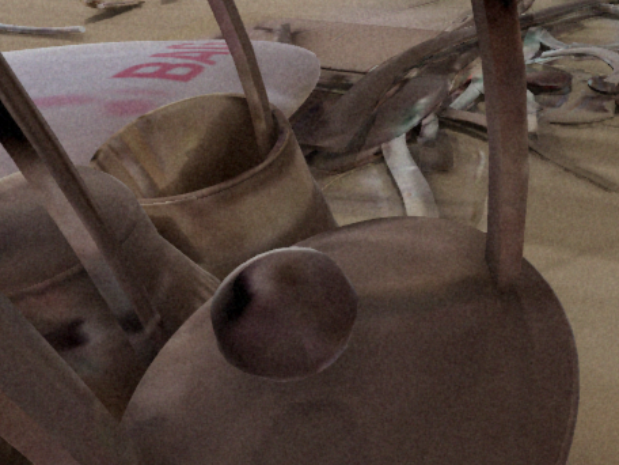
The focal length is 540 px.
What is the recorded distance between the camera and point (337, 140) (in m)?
0.363

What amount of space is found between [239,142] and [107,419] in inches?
8.01

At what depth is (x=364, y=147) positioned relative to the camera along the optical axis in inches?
14.57

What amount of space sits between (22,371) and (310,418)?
0.155 ft

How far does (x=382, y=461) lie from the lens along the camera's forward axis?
0.097 meters

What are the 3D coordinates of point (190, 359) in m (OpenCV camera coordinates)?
(-0.024, 0.028, 0.128)

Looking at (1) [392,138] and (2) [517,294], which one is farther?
(1) [392,138]

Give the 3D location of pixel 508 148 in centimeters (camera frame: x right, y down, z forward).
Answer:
(3.6, -1.5, 9.4)

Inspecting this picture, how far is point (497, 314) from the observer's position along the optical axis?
11.2 centimetres

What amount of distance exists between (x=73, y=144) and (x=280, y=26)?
0.934 feet

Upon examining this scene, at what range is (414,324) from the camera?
4.52 inches

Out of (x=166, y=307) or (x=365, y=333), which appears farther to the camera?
(x=166, y=307)

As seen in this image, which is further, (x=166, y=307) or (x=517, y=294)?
(x=166, y=307)

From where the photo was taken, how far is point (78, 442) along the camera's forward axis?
0.295ft

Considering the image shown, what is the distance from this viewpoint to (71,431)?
3.51 inches

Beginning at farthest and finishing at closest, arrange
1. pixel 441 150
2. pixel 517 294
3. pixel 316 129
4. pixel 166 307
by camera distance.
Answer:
pixel 316 129
pixel 441 150
pixel 166 307
pixel 517 294

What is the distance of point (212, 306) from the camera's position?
0.095m

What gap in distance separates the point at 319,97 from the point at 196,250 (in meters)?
0.253

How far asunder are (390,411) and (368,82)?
33.8cm

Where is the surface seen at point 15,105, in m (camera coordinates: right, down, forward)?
(-0.052, -0.023, 0.119)

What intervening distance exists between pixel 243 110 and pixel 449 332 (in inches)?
7.43

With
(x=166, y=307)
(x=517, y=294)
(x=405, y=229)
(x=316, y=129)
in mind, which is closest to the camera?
(x=517, y=294)

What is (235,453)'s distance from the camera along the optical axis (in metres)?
0.107
